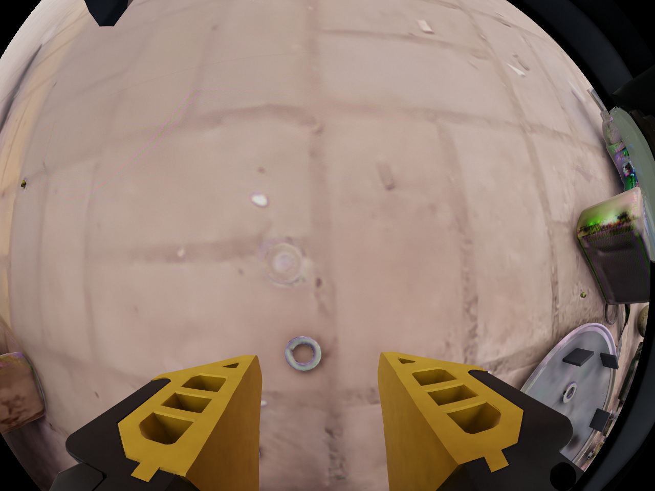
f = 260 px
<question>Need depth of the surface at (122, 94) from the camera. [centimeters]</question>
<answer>Approx. 17.4 centimeters</answer>
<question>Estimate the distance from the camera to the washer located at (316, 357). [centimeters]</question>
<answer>Approx. 14.8 centimeters</answer>
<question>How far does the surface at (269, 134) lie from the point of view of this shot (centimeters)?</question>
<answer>Approx. 17.0 centimeters</answer>
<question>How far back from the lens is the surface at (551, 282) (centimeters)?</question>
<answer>Approx. 16.3 centimeters</answer>
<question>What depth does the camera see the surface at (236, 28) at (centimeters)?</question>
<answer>Approx. 18.5 centimeters</answer>
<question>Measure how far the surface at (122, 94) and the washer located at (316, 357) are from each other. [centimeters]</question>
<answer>Approx. 30.1 centimeters</answer>
